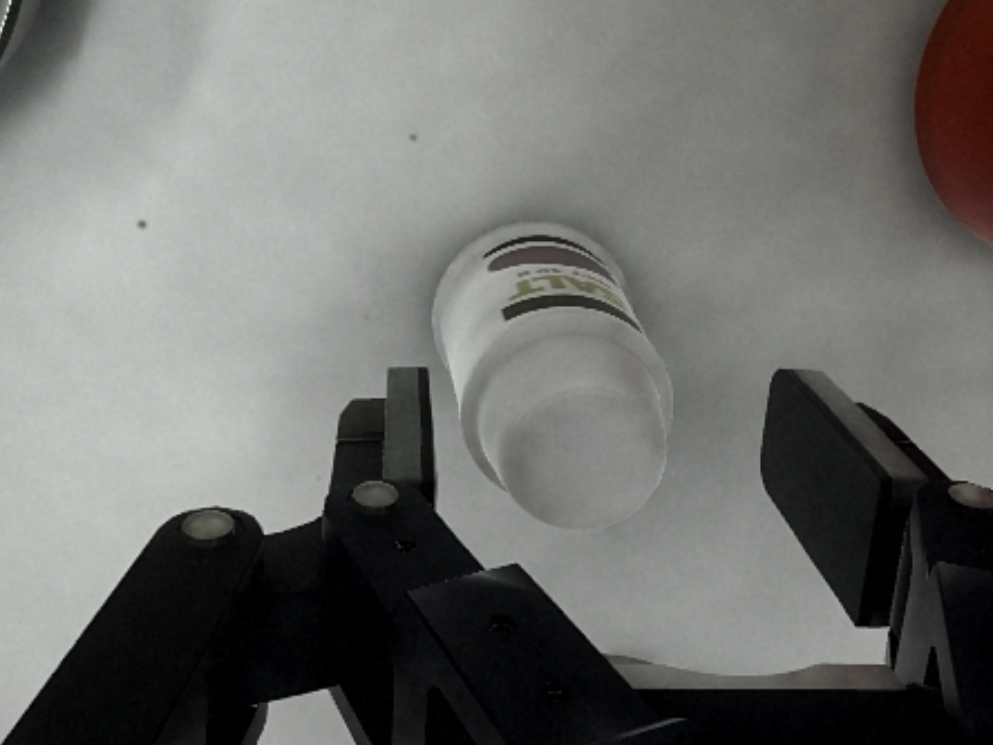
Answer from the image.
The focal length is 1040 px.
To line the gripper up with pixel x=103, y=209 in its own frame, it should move 0.096 metres to the left and 0.016 metres up.
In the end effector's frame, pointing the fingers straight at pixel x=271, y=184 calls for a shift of 0.058 metres to the left and 0.022 metres up.
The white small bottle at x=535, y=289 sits 0.036 metres from the gripper's fingertips.
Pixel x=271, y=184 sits 0.093 metres from the gripper's fingertips.
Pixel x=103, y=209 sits 0.119 metres from the gripper's fingertips.
